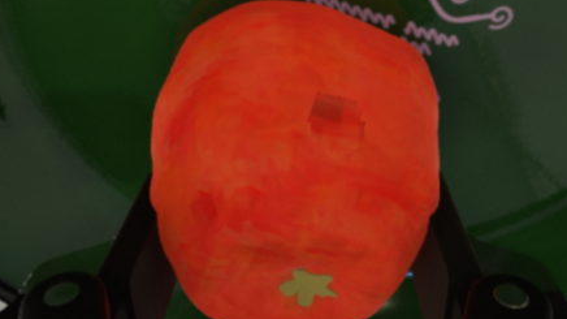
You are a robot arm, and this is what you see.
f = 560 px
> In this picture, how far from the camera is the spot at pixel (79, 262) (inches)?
Around 4.0 in
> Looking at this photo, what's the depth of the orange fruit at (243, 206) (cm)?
Around 9.3 cm
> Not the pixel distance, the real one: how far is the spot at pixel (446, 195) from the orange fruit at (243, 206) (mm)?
Around 42 mm
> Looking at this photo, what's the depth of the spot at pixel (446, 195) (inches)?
Around 4.3 in
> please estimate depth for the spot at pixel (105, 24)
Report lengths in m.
Around 0.125 m
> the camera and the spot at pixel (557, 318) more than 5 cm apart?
Yes
